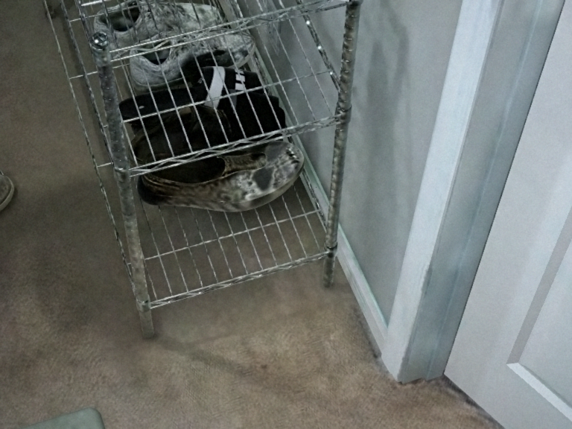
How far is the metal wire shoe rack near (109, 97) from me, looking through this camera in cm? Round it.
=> about 176 cm
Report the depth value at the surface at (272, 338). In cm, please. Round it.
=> about 241 cm
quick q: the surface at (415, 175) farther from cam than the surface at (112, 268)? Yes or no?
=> no
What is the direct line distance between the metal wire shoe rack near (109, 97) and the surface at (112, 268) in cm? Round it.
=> about 78 cm
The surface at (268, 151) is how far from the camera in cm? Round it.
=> about 236 cm
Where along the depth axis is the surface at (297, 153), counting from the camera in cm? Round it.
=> about 237 cm
